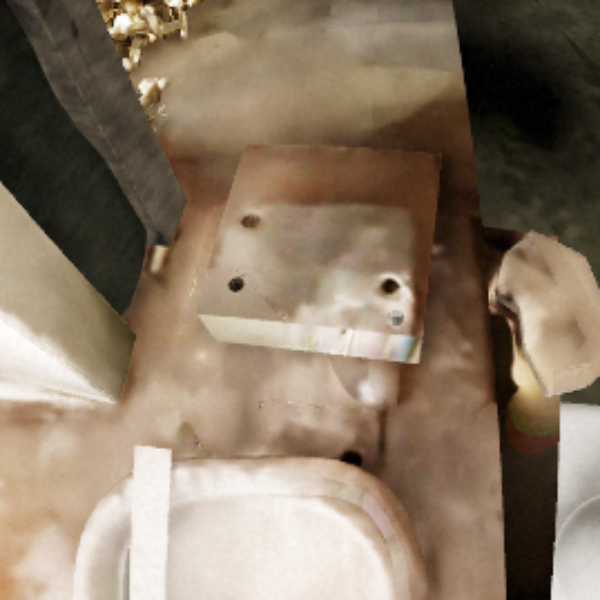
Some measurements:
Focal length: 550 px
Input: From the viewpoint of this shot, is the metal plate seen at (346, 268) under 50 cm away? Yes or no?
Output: yes
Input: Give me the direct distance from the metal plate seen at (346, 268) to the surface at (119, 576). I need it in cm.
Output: ~18.3 cm
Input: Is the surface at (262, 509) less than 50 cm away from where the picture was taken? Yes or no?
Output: yes
